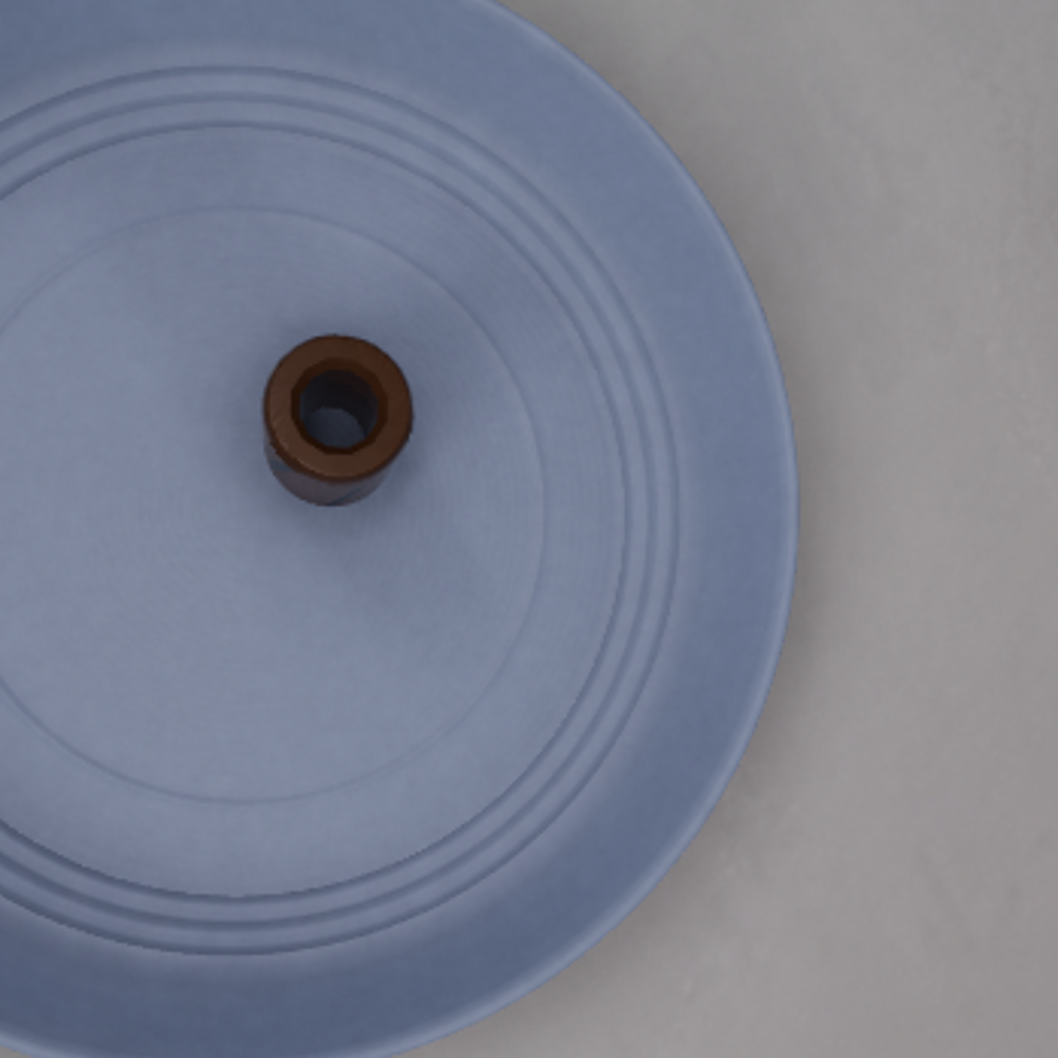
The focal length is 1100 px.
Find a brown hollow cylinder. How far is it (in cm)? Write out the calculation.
Pixel: (338, 359)
Endpoints: (260, 419), (415, 419)
Apparent span = 415 - 260 = 155 px
True span ≈ 2.6 cm
Distance from the camera = focal length · true span / apparent span = 1100 · 2.6 / 155 = 18.5 cm
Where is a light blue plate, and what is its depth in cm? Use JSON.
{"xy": [40, 186], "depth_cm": 20.9}
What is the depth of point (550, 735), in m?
0.215
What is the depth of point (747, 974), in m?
0.222
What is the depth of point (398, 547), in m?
0.214
